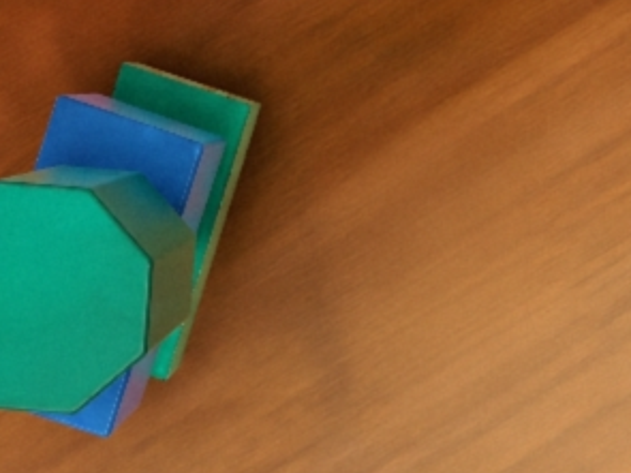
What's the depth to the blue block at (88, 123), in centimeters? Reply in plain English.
From the lens, the blue block at (88, 123) is about 28.8 centimeters away.

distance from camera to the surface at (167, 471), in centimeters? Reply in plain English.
Relative to the camera, the surface at (167, 471) sits at a depth of 34.0 centimeters.

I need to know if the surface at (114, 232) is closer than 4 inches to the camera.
Nope.

